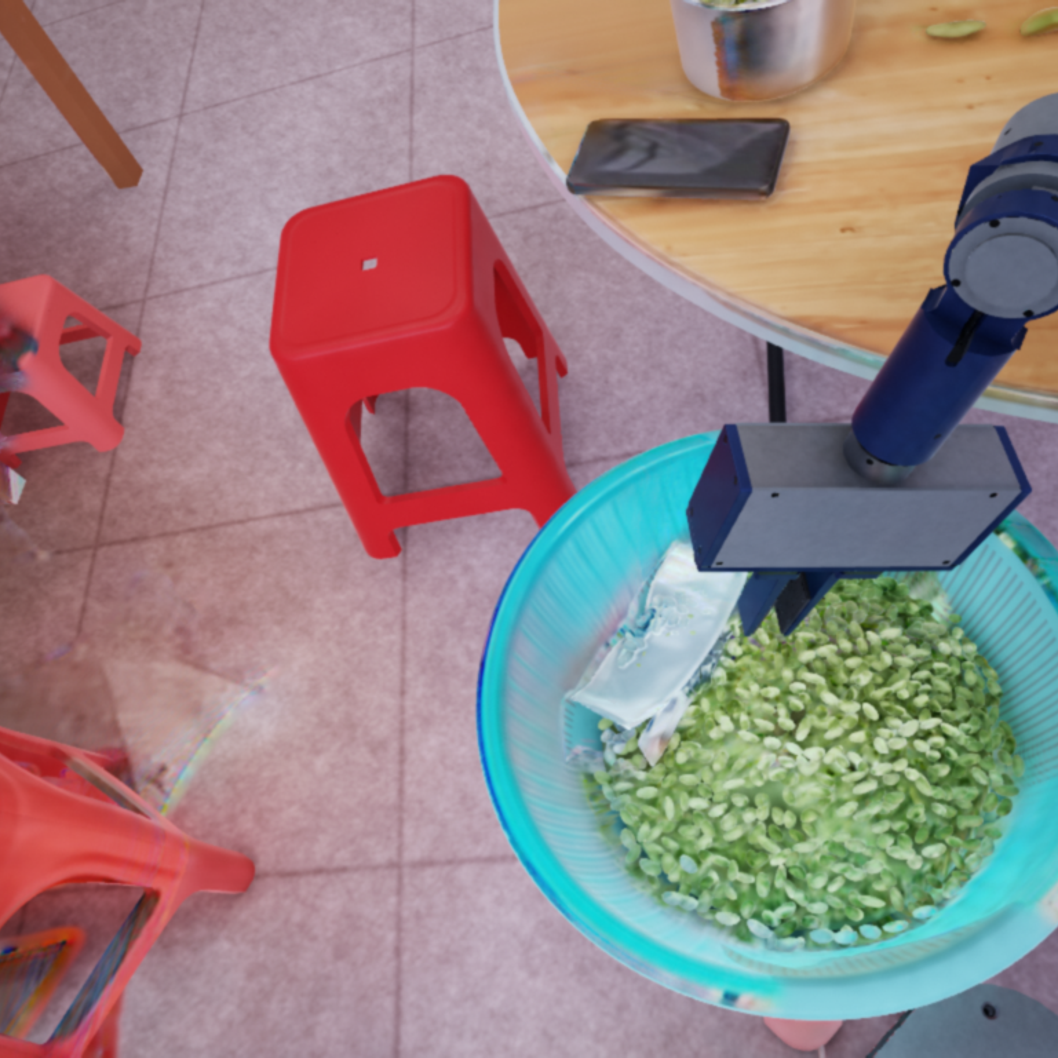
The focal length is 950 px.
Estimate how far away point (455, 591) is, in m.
1.471
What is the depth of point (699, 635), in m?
0.800
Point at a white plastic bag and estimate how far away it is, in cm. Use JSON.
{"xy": [657, 668], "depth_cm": 79.7}
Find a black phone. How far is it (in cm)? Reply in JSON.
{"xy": [641, 145], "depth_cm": 74.6}
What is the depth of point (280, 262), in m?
1.263
